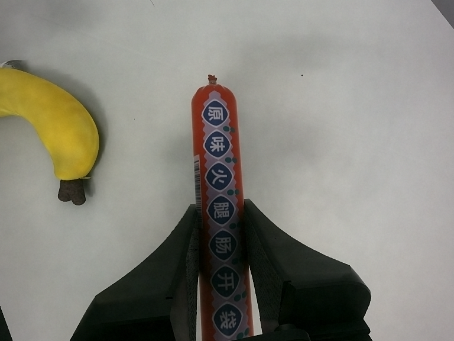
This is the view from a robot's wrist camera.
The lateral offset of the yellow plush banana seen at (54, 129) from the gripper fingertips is 15 cm left.
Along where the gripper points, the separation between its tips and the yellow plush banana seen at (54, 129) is 8 cm.
